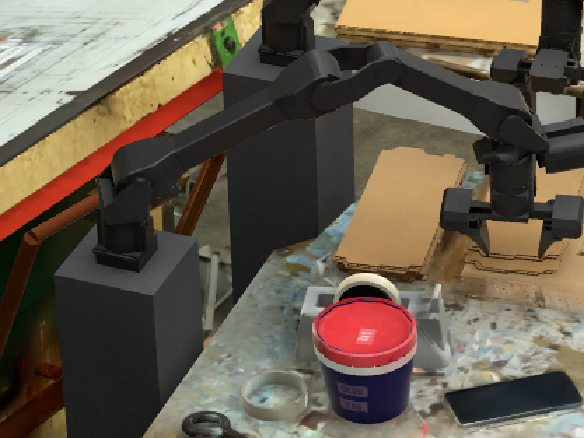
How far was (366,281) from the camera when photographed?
425.1 cm

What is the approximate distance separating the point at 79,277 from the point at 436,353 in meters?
0.47

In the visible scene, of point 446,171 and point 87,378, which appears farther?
point 446,171

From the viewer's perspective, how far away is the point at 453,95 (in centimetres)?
417.0

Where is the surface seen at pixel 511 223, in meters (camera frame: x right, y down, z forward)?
(0.299, 0.006, 4.476)

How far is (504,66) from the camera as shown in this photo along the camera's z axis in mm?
4614

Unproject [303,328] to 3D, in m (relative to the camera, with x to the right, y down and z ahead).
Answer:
(0.015, 0.142, 4.274)

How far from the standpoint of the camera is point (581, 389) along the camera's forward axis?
13.865 ft

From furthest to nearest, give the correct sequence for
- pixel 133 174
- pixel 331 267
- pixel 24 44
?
1. pixel 24 44
2. pixel 331 267
3. pixel 133 174

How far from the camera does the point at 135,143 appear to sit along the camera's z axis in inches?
165.01

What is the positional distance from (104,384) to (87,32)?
0.77 metres

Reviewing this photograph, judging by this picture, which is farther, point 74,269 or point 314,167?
point 314,167

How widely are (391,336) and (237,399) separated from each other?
23.1cm

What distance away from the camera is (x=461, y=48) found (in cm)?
495.3

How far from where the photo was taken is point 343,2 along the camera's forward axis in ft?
16.74

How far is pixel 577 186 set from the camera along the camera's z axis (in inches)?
179.02

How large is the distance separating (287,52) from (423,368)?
1.927ft

